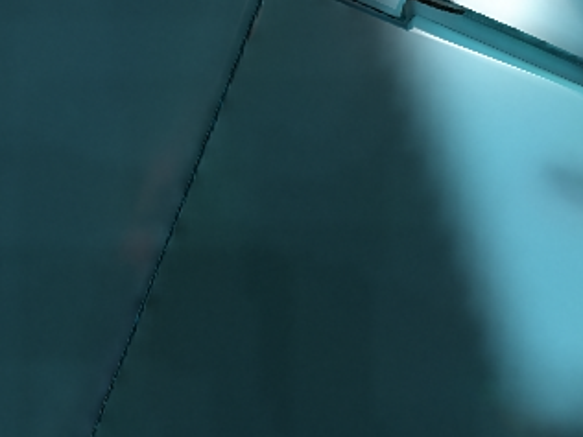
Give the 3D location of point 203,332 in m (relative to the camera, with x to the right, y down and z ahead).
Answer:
(-0.006, 0.007, 0.074)

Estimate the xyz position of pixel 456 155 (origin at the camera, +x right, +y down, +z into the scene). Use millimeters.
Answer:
(10, -4, 69)

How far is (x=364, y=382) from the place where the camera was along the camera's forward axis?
0.245 feet

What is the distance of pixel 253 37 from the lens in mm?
67

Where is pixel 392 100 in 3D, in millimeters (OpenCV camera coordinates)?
(6, -7, 68)

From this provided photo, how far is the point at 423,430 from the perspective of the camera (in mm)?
76

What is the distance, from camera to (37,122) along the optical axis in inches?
2.74

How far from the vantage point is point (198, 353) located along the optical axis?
2.93 inches

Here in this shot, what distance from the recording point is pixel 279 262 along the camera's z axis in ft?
0.24

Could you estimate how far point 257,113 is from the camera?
6.9cm

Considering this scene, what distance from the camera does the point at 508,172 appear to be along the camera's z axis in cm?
6.9

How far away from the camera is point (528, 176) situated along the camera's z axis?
69 mm
